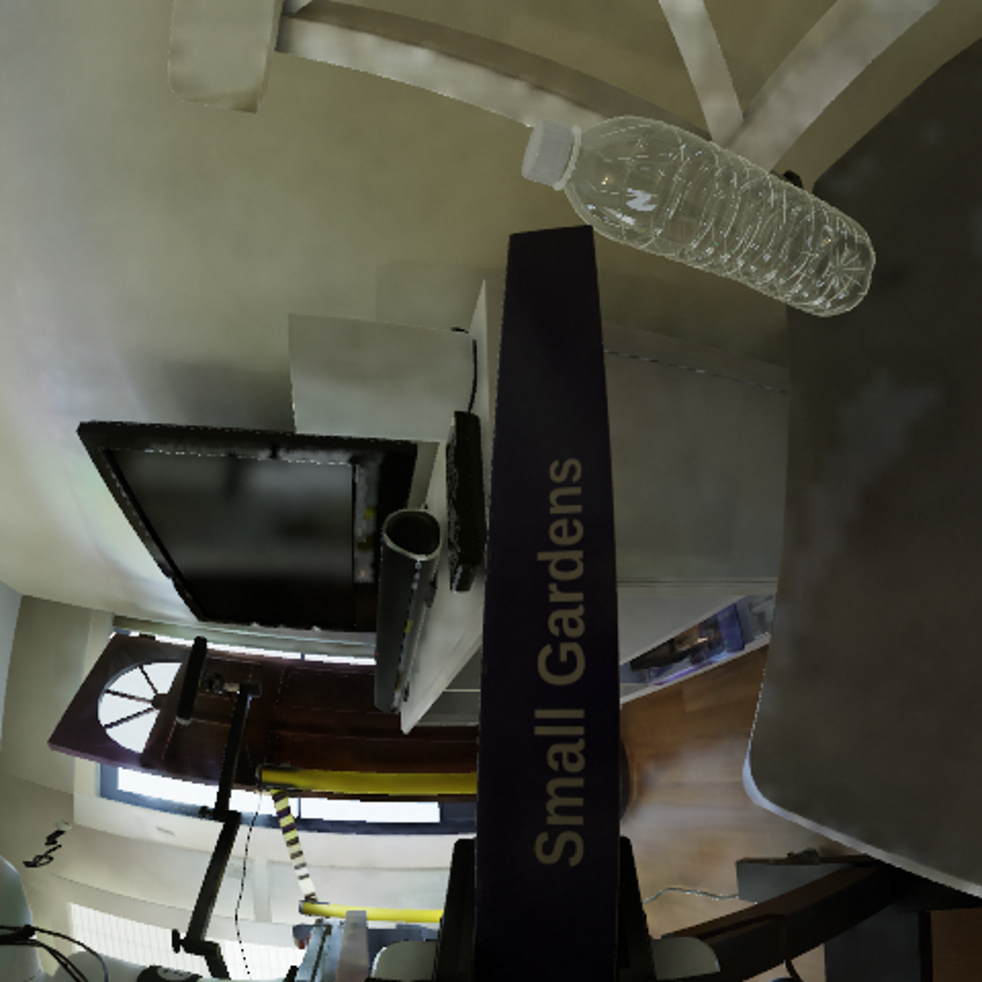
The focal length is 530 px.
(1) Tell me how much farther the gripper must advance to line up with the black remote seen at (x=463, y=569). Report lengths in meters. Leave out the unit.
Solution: 0.287
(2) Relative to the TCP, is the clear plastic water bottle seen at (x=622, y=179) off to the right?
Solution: yes
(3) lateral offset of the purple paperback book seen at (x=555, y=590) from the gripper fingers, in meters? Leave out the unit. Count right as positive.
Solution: +0.002
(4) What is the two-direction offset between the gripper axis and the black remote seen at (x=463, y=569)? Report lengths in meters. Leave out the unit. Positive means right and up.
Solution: -0.056, -0.048
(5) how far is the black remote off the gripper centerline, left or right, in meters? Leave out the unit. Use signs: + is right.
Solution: -0.056
